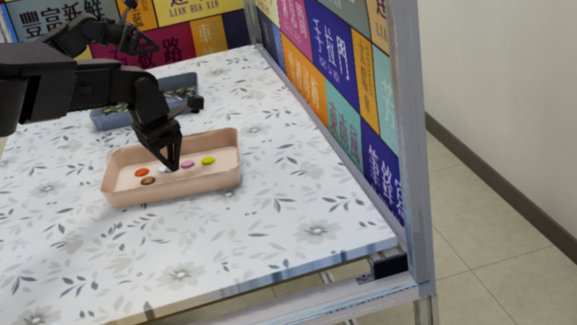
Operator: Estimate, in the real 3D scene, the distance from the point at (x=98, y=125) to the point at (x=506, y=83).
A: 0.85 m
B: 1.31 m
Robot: B: 1.31 m
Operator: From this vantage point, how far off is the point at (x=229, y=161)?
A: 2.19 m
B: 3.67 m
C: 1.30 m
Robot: C: 1.30 m
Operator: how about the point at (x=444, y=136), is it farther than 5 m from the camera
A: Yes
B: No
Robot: B: No
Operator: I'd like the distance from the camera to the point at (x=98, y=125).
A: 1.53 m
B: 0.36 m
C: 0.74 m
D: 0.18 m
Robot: A: 1.53 m
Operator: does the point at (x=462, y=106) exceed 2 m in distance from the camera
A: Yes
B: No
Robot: A: Yes
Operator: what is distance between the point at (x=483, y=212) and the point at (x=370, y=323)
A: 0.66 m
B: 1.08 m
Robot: A: 0.66 m
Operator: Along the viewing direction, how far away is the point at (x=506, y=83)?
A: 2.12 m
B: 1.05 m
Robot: A: 2.12 m
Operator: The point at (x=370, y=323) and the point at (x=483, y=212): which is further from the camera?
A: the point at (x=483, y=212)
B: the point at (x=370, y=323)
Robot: A: the point at (x=483, y=212)
